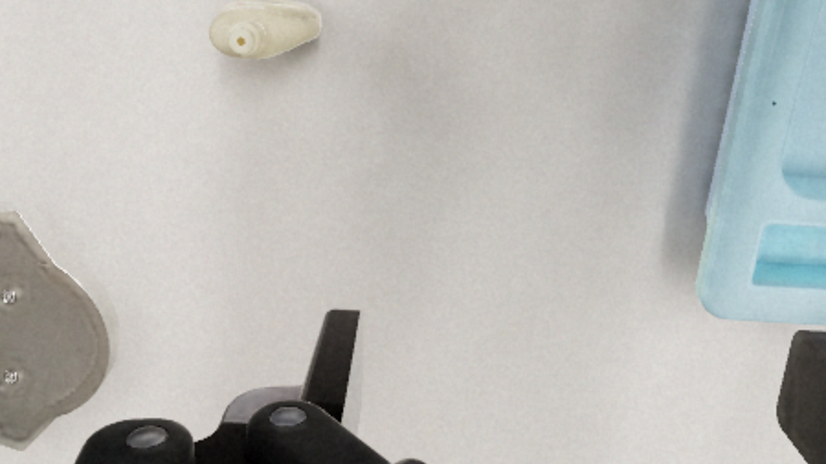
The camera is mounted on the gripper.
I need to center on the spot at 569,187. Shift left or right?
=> right
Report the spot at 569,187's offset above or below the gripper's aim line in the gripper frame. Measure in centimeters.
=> down by 7.7
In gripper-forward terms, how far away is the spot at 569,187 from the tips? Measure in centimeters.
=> 37.4
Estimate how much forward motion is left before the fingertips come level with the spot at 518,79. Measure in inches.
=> 14.6
